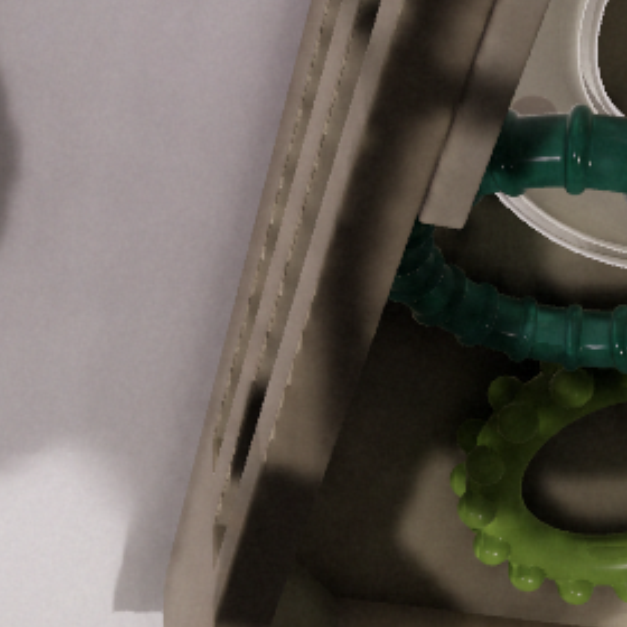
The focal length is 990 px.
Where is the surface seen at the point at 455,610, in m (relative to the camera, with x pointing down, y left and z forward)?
(0.067, -0.032, 0.235)

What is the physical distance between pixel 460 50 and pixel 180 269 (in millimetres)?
88

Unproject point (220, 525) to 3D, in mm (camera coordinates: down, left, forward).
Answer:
(35, 15, 166)

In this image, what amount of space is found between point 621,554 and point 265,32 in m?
0.131

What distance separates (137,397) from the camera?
0.194 m

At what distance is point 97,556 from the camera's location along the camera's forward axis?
22.1 cm

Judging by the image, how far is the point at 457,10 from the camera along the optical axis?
0.096m

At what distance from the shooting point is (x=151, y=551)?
22.1cm

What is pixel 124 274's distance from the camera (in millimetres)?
176

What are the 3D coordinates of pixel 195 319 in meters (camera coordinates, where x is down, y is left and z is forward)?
(0.001, 0.022, 0.183)

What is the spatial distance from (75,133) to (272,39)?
36 millimetres

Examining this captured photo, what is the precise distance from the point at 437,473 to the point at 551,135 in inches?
3.91

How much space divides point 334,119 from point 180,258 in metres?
0.060

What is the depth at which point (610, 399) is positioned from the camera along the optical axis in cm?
18.2

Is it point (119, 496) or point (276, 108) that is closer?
point (276, 108)

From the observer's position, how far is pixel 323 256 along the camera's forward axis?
11.4cm

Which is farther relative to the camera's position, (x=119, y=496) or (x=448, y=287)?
(x=119, y=496)

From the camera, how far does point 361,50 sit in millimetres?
118

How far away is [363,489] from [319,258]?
10.3 cm

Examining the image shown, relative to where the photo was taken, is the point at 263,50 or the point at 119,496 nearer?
the point at 263,50

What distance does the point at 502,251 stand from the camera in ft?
0.575
